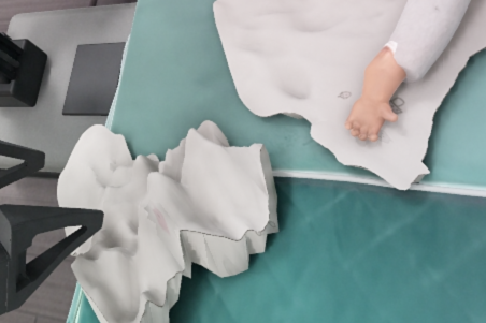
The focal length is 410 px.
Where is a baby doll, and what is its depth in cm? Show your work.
Location: (449, 2)
Edge pixels: (389, 38), (434, 63)
Span in the image = sqrt((434 - 389)**2 + (63 - 38)**2) = 51 px
Actual span ~ 3.8 cm
Depth = focal length * actual span / span in the image = 410 * 3.8 / 51 = 30.5 cm
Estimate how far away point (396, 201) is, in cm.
33.1
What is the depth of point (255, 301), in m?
0.345
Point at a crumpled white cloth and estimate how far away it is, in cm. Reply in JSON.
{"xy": [209, 200], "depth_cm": 34.4}
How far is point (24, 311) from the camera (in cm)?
115.6
